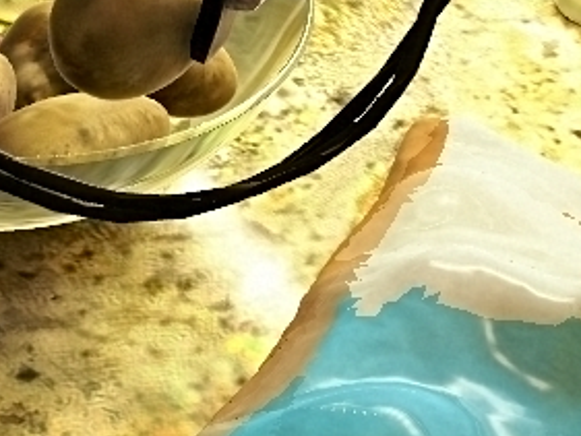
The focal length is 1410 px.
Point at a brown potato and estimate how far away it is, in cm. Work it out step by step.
Position in the image: (94, 29)
Endpoints: (54, 6), (193, 32)
Apparent span = sqrt((193 - 54)^2 + (32 - 6)^2) = 141 px
Real span ≈ 4.9 cm
Distance from the camera = focal length * real span / apparent span = 1410 * 4.9 / 141 = 49.0 cm
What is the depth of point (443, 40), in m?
0.798
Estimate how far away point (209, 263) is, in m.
0.628
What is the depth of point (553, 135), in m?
0.733
